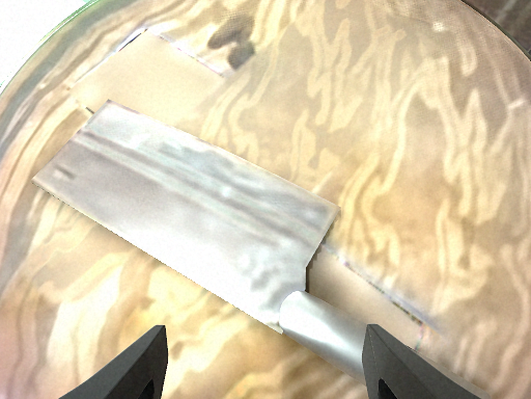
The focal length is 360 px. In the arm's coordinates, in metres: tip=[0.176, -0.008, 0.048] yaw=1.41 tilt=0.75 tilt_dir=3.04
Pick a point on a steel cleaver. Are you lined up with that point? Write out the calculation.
Steel cleaver: pixel (122, 151)
Spot straight below the gripper: (270, 337)
Error right in the picture ~ -0.114 m
Error up in the picture ~ 0.129 m
Picture right, in the arm's axes = (cos(yaw), sin(yaw)) = (cos(1.41), sin(1.41)) = (0.160, 0.987)
Picture up, in the arm's axes = (-sin(yaw), cos(yaw)) = (-0.987, 0.160)
Move = error right * picture right + error up * picture up = -0.114 * (0.160, 0.987) + 0.129 * (-0.987, 0.160) = (-0.146, -0.092) m
Target = tip + move = (0.176, -0.008) + (-0.146, -0.092) = (0.030, -0.100) m
Distance to move = sqrt((-0.146)**2 + (-0.092)**2) = 0.173 m
Lined up (within 0.02 m)? 0.173 >= 0.02, so no
